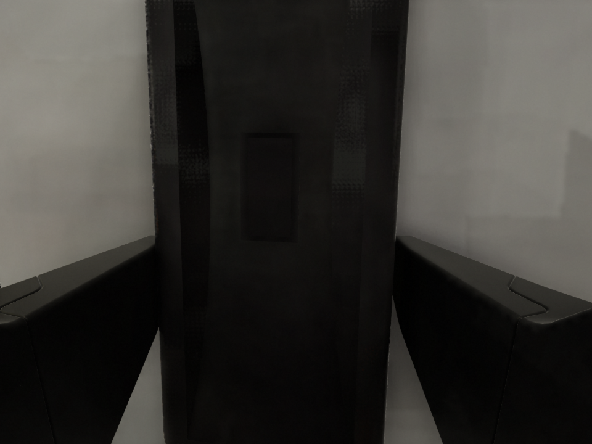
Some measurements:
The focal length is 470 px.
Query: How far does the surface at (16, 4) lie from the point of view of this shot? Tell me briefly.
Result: Roughly 126 mm.
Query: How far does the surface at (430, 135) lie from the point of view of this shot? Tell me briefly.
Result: Roughly 111 mm.
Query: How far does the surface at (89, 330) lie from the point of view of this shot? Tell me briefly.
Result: Roughly 72 mm.
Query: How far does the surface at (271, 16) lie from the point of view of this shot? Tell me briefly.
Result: Roughly 84 mm.
